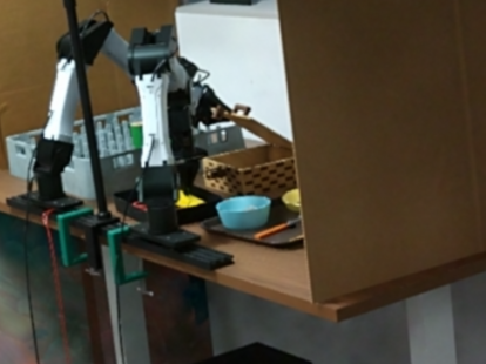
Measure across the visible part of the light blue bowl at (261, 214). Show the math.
Real span ≈ 10.7 cm
Opposite edges: (219, 215), (268, 211)
Span in the image = √((268 − 219)² + (215 − 211)²) = 49 px
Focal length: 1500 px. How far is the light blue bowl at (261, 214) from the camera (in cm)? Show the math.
Distance from the camera = focal length × real span ÷ span in the image = 1500 × 10.7 ÷ 49 = 327.6 cm
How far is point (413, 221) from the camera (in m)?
2.839
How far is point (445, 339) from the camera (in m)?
3.107
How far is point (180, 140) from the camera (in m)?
3.453
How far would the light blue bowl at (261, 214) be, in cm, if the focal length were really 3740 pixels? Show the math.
Distance from the camera = focal length × real span ÷ span in the image = 3740 × 10.7 ÷ 49 = 816.7 cm
